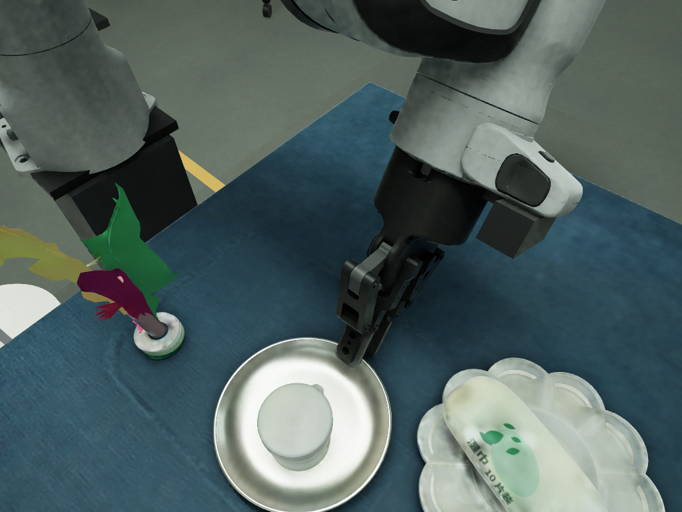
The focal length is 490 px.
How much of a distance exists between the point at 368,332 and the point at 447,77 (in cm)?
18.9

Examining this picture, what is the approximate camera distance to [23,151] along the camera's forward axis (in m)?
0.584

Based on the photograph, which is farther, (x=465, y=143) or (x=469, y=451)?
(x=469, y=451)

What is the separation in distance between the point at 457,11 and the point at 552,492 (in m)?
0.301

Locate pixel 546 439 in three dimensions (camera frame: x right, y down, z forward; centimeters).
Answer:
(14.6, 13.0, 35.0)

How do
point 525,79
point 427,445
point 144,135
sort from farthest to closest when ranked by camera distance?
point 144,135 > point 427,445 > point 525,79

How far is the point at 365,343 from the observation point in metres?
0.385

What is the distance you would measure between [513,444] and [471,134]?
21.6 centimetres

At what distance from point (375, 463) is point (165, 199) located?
460 mm

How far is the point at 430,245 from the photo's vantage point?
381 millimetres

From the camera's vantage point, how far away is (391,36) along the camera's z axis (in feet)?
0.806

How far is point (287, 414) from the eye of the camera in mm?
350

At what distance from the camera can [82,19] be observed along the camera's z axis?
49.1cm

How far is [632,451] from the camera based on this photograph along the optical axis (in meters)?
0.374

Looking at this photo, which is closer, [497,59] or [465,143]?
[497,59]

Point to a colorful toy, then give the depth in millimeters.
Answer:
[116, 285], 355 millimeters

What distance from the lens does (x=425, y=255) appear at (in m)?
0.375

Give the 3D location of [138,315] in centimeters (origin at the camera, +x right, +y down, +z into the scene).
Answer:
(-16.2, 4.7, 39.4)
